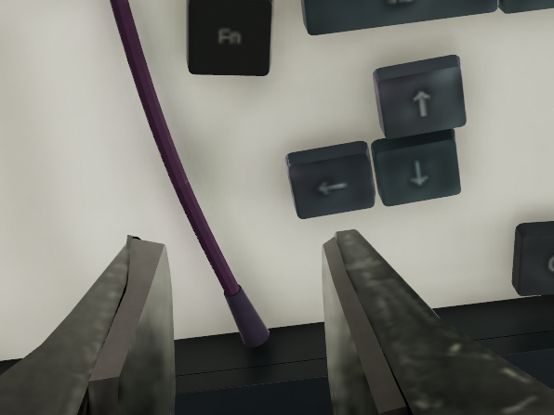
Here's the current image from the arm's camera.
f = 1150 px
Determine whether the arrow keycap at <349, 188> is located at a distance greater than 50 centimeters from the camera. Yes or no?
no
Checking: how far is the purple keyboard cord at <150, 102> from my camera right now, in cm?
around 21.4 centimeters
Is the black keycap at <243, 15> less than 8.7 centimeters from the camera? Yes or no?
no
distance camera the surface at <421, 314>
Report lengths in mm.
around 110 millimeters
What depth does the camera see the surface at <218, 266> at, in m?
around 0.232 meters
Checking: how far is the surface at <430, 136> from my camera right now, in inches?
around 8.7 inches
